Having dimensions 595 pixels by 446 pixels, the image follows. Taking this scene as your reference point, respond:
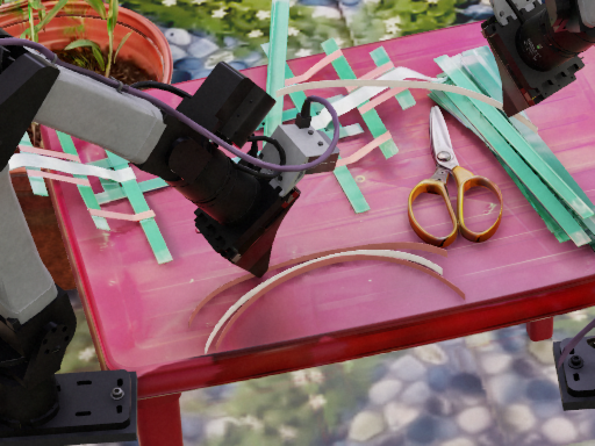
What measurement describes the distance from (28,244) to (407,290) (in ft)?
1.460

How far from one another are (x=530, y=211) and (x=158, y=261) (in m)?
0.396

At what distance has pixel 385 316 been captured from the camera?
223.8 centimetres

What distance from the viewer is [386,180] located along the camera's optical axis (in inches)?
94.05

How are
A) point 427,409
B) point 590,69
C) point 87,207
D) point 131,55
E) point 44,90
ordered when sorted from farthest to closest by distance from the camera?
point 131,55, point 427,409, point 590,69, point 87,207, point 44,90

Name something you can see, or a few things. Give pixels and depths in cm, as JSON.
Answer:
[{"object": "white strip", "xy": [260, 287], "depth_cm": 226.7}, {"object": "brown handled scissors", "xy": [437, 136], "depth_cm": 242.0}, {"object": "green strip", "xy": [561, 220], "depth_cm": 230.2}, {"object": "pink strip", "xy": [372, 257], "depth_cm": 229.6}]

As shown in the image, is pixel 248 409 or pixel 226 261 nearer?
pixel 226 261

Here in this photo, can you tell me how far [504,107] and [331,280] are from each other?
27.1 cm

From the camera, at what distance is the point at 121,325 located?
2.240 metres

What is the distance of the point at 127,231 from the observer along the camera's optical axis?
7.698 feet

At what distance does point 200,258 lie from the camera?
231.0 centimetres

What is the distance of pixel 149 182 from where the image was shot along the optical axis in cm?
239.8

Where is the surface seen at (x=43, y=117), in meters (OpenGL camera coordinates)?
(-0.220, 0.091, -1.918)

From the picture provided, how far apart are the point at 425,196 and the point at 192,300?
0.286m

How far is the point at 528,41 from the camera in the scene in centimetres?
224.0

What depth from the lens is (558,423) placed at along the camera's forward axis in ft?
9.151

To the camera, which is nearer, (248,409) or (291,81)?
(291,81)

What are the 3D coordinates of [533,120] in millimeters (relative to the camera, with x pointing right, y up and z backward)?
(261, 114, -2446)
